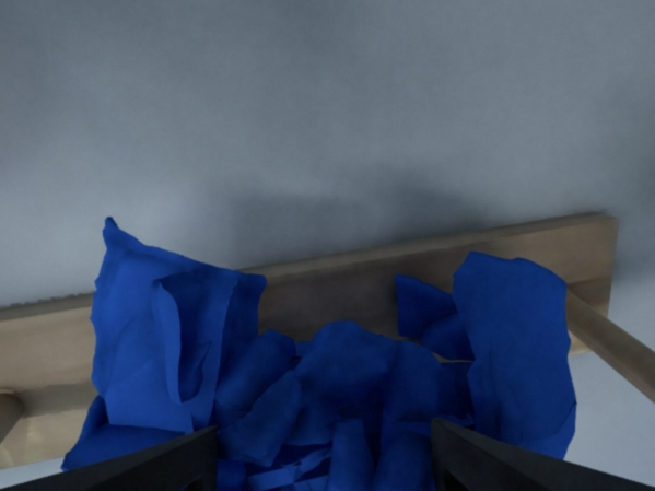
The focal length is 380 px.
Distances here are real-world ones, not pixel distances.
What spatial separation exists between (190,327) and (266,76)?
11.0 centimetres

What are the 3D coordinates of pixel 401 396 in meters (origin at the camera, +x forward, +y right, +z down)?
(0.124, 0.025, 0.050)

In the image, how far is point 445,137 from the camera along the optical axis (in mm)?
182

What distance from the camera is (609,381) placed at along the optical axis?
0.241 metres

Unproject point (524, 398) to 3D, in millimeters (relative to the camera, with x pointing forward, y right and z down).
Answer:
(102, 54, 42)

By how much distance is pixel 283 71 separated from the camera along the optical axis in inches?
6.60

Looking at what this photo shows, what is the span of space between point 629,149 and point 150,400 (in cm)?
24.7

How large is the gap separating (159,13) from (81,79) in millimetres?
42

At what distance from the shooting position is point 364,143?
0.591 ft

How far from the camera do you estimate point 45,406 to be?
0.189m

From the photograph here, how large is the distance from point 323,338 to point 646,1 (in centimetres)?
21.2

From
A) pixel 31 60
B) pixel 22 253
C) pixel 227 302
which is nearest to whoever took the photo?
pixel 227 302

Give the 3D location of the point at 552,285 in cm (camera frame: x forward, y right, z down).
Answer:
(11.4, 6.9, 1.2)

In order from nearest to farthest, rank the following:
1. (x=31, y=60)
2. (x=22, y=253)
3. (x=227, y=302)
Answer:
1. (x=227, y=302)
2. (x=31, y=60)
3. (x=22, y=253)

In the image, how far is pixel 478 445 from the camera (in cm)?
7.4

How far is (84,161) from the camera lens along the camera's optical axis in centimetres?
17.3

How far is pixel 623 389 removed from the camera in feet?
0.801

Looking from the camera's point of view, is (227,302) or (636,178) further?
(636,178)

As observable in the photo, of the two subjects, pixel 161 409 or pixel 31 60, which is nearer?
pixel 161 409

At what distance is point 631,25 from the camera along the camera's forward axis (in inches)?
6.81

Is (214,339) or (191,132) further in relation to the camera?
(191,132)

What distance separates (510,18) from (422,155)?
0.230 ft

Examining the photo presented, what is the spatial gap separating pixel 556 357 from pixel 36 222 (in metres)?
0.216
